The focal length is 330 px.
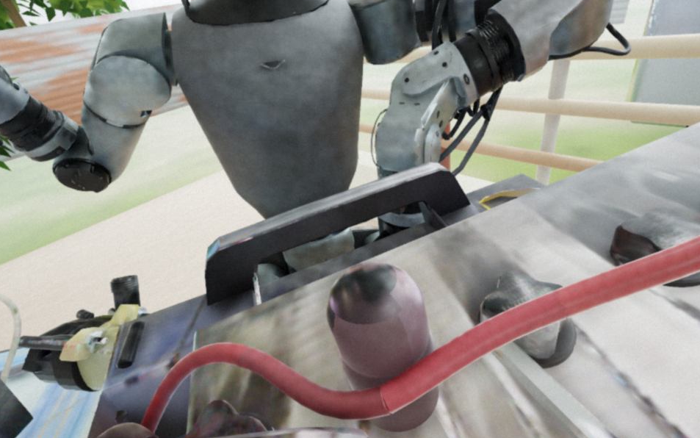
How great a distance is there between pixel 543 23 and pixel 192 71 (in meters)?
0.322

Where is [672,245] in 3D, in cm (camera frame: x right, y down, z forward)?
(8.7, 0.7, 9.0)

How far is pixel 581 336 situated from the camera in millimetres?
86

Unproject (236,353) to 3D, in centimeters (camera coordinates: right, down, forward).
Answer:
(-2.7, 3.2, 7.7)

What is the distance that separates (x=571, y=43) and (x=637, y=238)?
0.888 feet

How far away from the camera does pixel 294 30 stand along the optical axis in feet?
1.119

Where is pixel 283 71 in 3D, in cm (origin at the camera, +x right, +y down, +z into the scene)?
(-7.0, -15.5, 35.1)

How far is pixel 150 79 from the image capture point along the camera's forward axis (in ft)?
1.140

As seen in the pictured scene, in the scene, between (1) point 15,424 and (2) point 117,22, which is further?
(2) point 117,22

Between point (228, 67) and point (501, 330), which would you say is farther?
point (228, 67)

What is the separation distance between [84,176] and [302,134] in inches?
11.80

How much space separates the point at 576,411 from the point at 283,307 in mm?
88

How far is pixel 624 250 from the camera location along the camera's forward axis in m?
0.100

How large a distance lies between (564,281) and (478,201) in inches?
4.98

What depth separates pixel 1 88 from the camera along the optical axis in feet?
1.154

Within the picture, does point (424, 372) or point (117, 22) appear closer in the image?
point (424, 372)

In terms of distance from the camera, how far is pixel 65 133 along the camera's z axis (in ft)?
1.362

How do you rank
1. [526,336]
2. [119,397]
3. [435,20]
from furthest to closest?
1. [435,20]
2. [119,397]
3. [526,336]

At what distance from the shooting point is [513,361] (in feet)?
0.264

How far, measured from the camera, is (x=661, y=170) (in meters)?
0.134

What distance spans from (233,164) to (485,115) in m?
0.299

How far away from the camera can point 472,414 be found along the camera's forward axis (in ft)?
0.253

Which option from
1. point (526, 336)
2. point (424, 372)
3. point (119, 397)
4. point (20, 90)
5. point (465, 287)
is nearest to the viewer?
point (424, 372)
